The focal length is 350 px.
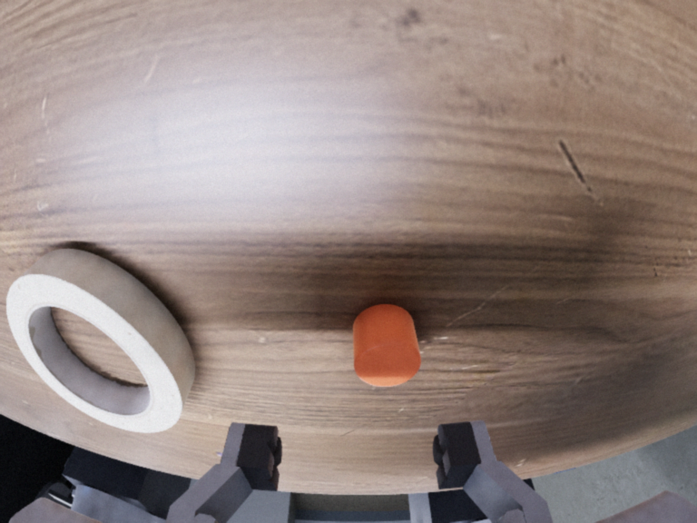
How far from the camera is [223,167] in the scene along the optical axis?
0.382ft

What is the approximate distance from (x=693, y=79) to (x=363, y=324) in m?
0.191

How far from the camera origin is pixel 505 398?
0.605ft

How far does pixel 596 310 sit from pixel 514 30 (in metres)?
0.140

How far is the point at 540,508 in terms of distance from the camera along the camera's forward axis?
0.069 m

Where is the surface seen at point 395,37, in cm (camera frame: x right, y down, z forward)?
(1.5, -7.0, 9.5)

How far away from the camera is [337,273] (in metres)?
0.139

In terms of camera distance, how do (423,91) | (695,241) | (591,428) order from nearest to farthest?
(423,91), (695,241), (591,428)

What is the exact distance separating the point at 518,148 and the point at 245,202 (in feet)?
0.331

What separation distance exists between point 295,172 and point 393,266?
0.052 metres

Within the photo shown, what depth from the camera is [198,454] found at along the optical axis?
0.729 feet

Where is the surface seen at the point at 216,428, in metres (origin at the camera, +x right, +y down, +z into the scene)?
(-0.085, 0.108, 0.200)

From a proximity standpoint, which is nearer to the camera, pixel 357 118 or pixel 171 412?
pixel 357 118

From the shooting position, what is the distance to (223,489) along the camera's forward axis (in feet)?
0.264

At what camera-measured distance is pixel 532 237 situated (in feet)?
0.428

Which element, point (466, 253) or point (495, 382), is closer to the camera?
point (466, 253)

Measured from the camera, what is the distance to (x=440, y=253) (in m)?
0.134
